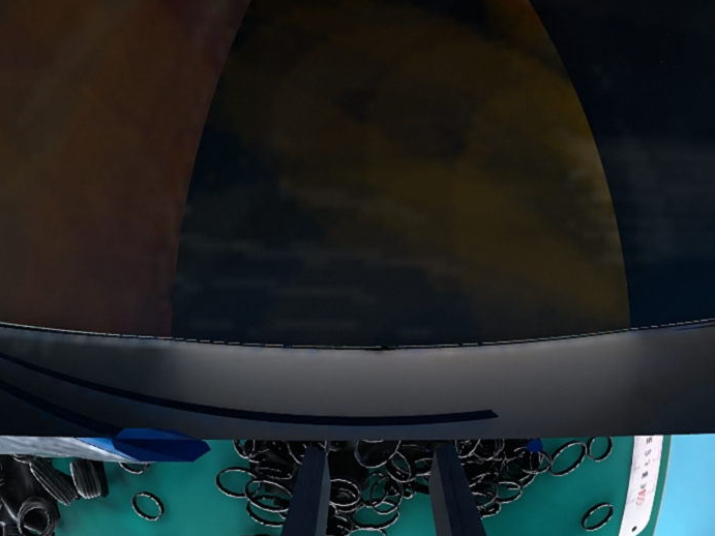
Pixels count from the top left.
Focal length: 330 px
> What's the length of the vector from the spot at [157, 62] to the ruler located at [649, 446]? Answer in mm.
Around 389 mm.
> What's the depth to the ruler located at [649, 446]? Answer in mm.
Approximately 148 mm.
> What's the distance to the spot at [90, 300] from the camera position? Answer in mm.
About 88 mm.
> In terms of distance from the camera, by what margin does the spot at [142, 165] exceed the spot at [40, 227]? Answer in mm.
That's about 51 mm.
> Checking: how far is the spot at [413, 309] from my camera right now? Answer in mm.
Looks like 140 mm.
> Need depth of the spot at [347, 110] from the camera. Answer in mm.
Its depth is about 165 mm.
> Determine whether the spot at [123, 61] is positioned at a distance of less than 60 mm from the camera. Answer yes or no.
no
